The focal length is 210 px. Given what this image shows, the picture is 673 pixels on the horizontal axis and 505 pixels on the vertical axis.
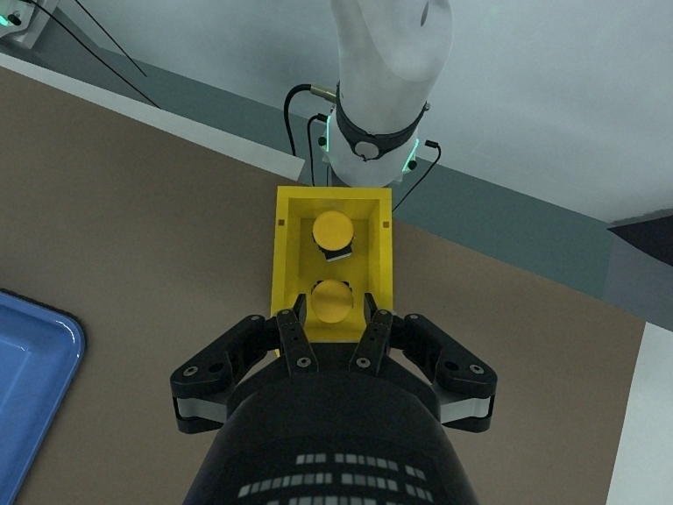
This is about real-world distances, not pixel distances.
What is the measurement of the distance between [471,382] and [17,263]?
49.4cm

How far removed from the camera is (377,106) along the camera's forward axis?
0.753 ft

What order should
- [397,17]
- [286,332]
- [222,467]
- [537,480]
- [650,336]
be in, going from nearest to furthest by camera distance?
[222,467], [286,332], [397,17], [537,480], [650,336]

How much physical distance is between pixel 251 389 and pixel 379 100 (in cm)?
26.4

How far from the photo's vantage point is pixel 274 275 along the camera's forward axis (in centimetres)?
19.5

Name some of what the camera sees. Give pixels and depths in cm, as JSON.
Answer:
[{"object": "yellow button", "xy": [327, 300], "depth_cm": 19.6}]

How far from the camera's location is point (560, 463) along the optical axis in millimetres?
250

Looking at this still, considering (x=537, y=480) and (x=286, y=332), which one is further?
(x=537, y=480)

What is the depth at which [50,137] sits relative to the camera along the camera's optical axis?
0.290 m

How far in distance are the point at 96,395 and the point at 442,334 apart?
1.267 feet

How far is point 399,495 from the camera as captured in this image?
3.4cm

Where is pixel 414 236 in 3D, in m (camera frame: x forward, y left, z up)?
(0.278, -0.101, 0.021)

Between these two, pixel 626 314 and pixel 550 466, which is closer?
pixel 550 466

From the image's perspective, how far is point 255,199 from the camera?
11.13 inches

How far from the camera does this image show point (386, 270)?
196mm

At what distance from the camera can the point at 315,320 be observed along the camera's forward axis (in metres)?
0.260

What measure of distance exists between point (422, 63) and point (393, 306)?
248 millimetres

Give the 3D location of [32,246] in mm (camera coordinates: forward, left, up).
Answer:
(273, 387, 7)
